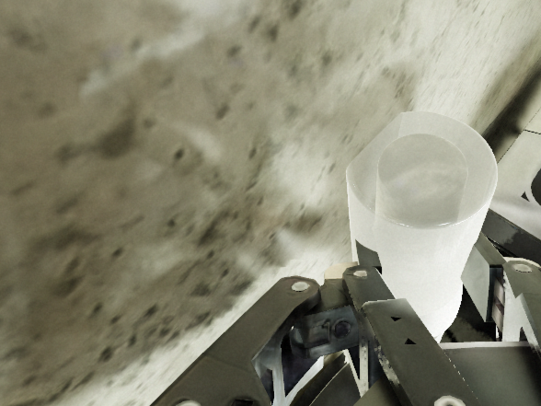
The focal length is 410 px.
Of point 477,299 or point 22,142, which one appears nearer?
point 22,142

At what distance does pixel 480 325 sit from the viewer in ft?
1.110

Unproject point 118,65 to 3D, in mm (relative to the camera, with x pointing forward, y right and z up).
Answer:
(58, -19, 18)

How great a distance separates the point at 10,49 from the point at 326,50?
0.058 m

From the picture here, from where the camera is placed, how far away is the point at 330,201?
141mm

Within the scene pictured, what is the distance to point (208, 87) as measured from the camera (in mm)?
71

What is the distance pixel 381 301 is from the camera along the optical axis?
0.100m

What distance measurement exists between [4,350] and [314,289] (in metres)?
0.069

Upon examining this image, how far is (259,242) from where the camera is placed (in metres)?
0.119

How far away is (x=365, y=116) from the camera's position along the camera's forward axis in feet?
0.402

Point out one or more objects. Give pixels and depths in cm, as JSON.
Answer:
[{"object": "cooking oil bottle", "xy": [445, 203], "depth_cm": 11.7}]

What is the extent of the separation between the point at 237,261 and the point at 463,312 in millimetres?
304

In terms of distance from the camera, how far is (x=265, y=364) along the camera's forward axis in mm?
100

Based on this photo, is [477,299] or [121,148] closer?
[121,148]

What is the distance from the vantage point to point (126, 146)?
6.7cm

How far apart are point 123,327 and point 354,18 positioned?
8.4 centimetres

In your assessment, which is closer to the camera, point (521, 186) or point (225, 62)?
point (225, 62)

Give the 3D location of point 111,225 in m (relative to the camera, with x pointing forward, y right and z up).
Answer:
(0.074, -0.025, -0.003)
